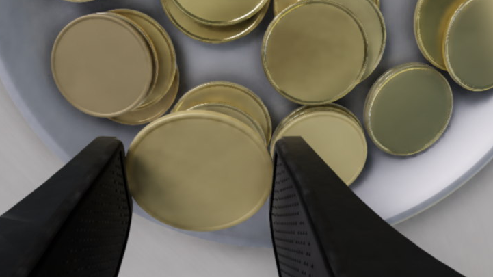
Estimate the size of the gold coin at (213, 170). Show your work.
Physical span ≈ 3.3 cm
Edges: (125, 170), (272, 170)
Apparent span = 272 − 125 = 147 px
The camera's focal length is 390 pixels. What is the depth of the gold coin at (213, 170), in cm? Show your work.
Depth = focal length × physical span ÷ apparent span = 390 × 3.3 ÷ 147 = 8.8 cm
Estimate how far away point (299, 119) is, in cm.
12.3
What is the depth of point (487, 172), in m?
0.139
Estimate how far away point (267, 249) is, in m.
0.154
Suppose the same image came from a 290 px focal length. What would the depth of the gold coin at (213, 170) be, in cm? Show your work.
Depth = focal length × physical span ÷ apparent span = 290 × 3.3 ÷ 147 = 6.5 cm
